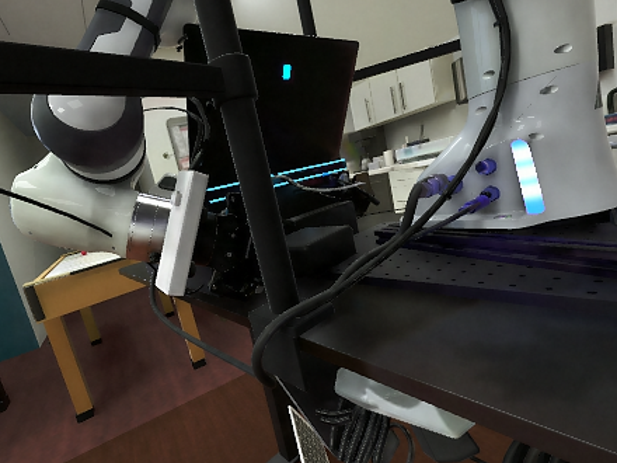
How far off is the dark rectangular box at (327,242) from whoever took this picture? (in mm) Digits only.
465
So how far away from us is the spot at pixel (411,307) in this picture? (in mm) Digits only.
344
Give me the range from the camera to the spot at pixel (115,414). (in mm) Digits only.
1496
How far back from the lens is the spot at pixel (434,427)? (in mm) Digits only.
276
